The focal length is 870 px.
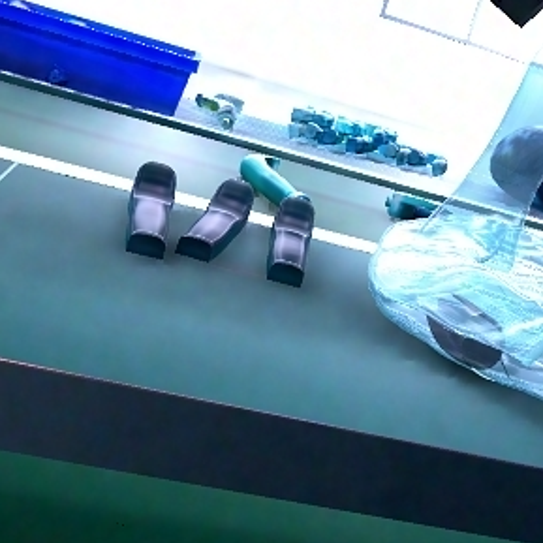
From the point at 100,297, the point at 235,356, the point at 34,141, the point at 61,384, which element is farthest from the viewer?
the point at 34,141

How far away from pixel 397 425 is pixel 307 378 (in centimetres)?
4.1

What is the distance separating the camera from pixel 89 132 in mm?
802

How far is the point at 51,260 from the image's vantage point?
0.387 metres

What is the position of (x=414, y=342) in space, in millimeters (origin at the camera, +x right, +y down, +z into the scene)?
(69, 35, 417)

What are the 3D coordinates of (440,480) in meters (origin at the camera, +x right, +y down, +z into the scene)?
(0.060, 0.074, 0.307)

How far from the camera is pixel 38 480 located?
1.667 metres

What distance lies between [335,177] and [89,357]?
0.720 m

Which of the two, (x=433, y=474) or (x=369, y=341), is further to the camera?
(x=369, y=341)

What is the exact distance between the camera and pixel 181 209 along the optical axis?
559 mm

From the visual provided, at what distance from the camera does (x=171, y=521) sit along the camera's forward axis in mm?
1648

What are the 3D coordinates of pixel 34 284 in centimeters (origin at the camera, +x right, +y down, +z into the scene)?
(-9.3, 0.5, 35.2)

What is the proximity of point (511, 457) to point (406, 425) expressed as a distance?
0.040 meters

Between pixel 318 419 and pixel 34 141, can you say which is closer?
pixel 318 419

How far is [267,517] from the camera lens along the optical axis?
1746 mm

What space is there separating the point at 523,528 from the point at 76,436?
0.535ft

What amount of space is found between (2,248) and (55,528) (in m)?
1.262

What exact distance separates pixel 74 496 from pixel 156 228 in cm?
130.4

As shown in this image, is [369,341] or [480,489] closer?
[480,489]

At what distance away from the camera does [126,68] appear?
99.9cm

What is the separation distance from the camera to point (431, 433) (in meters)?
0.314

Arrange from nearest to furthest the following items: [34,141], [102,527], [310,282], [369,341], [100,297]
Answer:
1. [100,297]
2. [369,341]
3. [310,282]
4. [34,141]
5. [102,527]

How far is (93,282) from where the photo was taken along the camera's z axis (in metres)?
0.373
